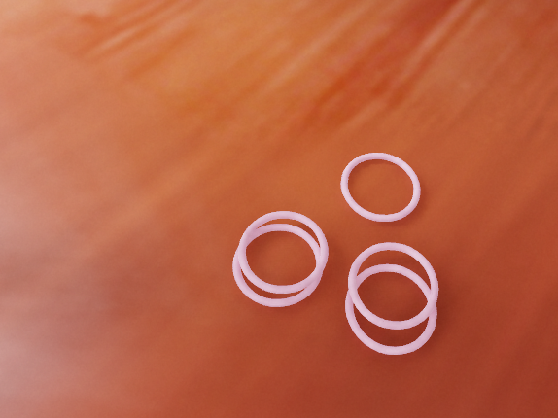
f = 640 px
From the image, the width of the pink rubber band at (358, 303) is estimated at 2 cm.
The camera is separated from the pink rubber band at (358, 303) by 14 cm.
